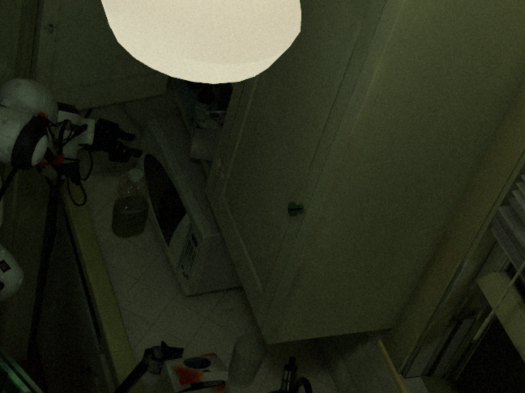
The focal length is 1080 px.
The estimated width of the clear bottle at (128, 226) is 0.10 m.
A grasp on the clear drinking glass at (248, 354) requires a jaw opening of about 0.08 m.
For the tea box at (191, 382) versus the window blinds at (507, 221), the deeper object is the tea box.
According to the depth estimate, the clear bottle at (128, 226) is 3.02 m from the camera.
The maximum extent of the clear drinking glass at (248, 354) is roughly 0.15 m.
